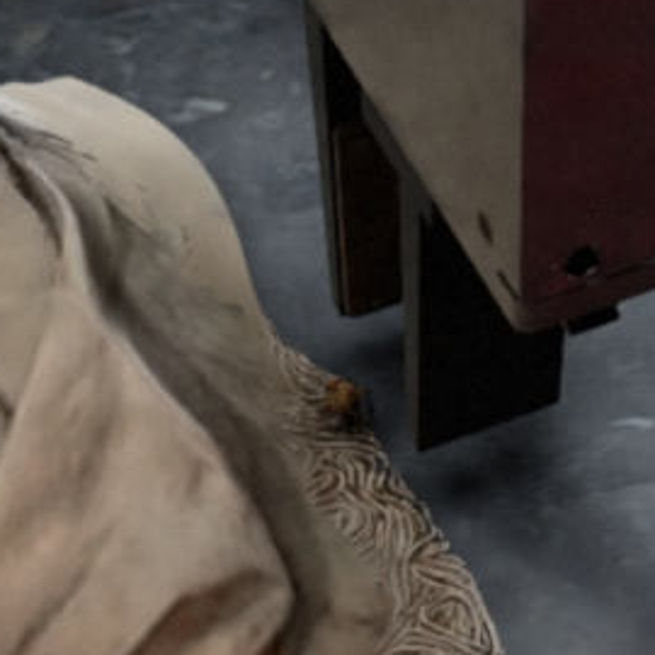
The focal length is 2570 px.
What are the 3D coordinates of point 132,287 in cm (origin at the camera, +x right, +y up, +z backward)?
(-3.4, 0.7, -45.0)

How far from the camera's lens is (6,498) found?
1.321ft

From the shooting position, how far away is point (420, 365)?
0.41 meters

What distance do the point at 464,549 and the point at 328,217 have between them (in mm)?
60

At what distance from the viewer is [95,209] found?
1.479 feet

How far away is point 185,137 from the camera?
0.49 meters

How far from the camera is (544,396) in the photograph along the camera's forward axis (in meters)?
0.43

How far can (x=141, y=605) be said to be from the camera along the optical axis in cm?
39.8

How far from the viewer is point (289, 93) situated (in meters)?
0.50

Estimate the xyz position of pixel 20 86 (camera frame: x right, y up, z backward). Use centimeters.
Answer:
(-5.8, 4.5, -49.1)

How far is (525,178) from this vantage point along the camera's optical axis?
30.0 centimetres

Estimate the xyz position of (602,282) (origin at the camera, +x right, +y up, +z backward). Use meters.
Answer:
(0.034, 0.006, -0.319)

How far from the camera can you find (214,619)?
40.3cm
